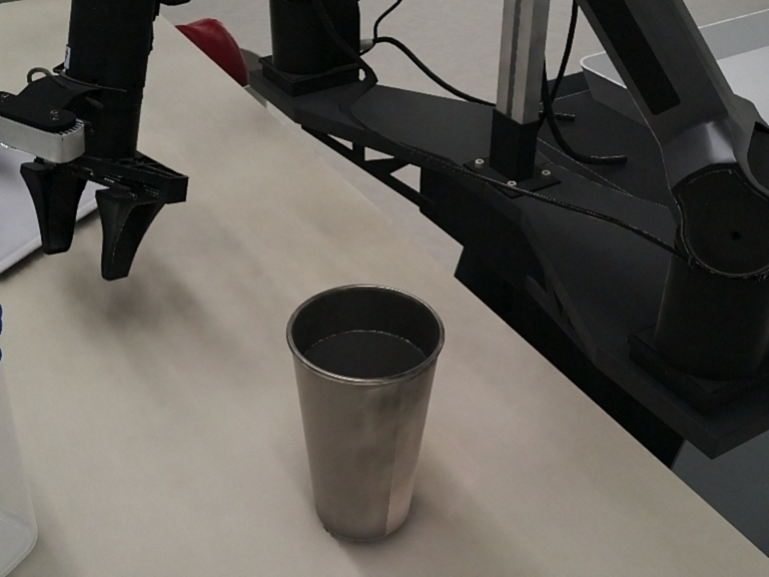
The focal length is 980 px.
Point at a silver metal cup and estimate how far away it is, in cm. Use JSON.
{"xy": [379, 381], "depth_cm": 52.2}
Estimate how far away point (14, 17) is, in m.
1.327
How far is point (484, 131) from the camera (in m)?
1.005
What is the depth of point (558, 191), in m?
0.904
